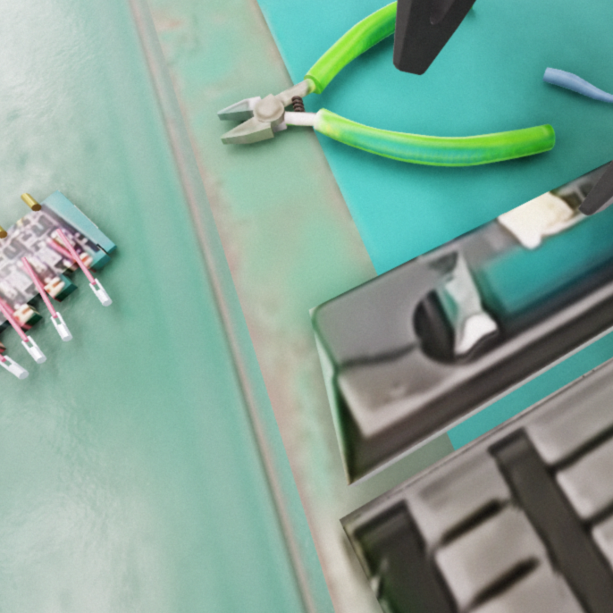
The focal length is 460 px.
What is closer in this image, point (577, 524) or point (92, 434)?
point (577, 524)

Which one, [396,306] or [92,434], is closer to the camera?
[396,306]

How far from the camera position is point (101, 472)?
167 millimetres

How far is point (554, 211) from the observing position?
0.12 m

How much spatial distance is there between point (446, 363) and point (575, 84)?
0.432ft

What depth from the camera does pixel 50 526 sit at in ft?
0.54

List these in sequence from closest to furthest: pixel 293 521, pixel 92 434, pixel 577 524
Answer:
pixel 577 524 < pixel 293 521 < pixel 92 434

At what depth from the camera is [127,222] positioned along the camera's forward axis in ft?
0.67

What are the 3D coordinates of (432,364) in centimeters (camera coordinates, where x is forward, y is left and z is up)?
(11.4, -3.4, -1.5)

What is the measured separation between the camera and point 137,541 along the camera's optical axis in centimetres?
15.6

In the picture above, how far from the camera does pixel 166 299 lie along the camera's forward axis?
186 millimetres

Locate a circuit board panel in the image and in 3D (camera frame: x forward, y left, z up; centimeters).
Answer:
(14, 284), at (19.8, 10.6, 0.8)

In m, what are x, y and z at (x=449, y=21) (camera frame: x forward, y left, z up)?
(0.134, -0.045, 0.087)

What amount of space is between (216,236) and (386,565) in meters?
0.13

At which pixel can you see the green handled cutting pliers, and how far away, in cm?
[256,112], 17.8 cm

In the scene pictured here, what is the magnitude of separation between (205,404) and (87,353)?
5.0cm

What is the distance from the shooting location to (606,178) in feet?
0.32

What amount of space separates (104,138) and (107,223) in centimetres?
4.5

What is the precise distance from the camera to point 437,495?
0.378ft
